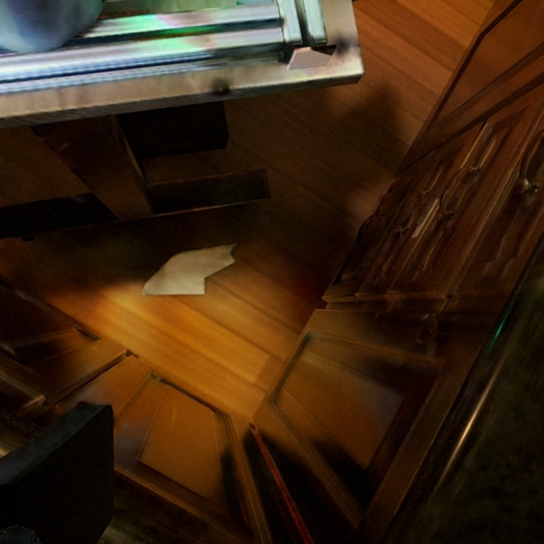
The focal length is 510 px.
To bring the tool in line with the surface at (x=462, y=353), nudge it right.
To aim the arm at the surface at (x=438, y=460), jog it 11.3 centimetres to the right and 11.7 centimetres down.
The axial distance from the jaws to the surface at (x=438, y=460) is 27.6 centimetres.
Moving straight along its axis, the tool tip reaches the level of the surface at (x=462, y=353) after 37.7 centimetres.
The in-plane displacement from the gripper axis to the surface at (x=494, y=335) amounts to 16.5 centimetres to the right and 2.5 centimetres down.
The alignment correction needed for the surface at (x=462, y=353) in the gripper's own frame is 16.9 centimetres to the right and 5.4 centimetres down.
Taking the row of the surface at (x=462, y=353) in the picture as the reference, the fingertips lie below it.
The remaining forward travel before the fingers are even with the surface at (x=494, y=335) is 29.7 centimetres.
